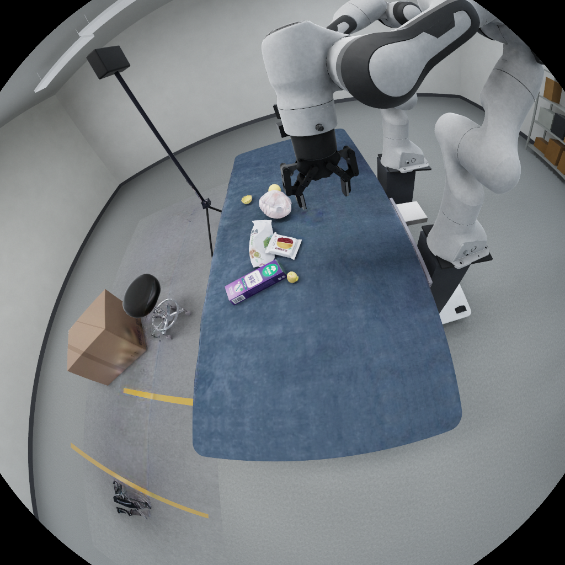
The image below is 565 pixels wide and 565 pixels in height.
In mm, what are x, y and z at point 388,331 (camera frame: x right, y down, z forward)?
(262, 120, 530)

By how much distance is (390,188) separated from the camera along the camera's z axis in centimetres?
92.1

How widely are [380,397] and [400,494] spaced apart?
94.6cm

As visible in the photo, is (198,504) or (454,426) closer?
(454,426)

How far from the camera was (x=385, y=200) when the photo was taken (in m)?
0.76

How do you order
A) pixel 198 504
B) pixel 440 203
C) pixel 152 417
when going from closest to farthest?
1. pixel 198 504
2. pixel 152 417
3. pixel 440 203

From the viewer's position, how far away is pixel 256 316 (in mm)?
659

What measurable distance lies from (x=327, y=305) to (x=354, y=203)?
41.6 cm

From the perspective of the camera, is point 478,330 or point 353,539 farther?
point 478,330

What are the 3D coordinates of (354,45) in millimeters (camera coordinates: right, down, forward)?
(76, -249, 148)

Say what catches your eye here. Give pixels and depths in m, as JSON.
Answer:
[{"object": "stool", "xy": [148, 287], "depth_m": 1.321}, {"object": "brown box", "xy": [111, 346], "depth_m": 1.402}, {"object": "small white snack bag", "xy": [280, 247], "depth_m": 0.733}, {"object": "white ruffled ball", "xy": [274, 201], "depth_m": 0.778}]

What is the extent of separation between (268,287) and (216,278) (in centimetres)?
20.5

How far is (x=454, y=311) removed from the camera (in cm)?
109.5

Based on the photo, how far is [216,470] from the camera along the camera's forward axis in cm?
104.6

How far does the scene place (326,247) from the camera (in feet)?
2.37

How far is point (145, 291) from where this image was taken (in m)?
1.31

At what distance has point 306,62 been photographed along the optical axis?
0.21m

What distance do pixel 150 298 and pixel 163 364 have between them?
22.83 inches
